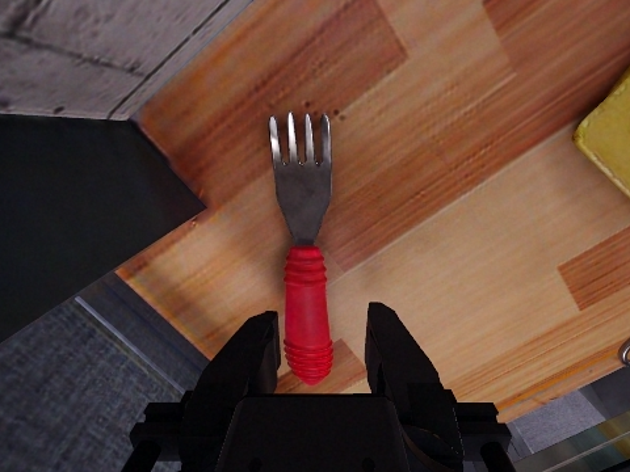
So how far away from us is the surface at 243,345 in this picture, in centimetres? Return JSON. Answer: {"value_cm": 10.3}
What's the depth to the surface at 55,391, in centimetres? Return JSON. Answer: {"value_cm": 16.4}
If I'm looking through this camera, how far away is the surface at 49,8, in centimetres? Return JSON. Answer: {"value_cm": 6.5}
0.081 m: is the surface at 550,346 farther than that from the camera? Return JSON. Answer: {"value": true}
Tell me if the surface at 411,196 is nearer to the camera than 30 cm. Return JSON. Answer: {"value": true}
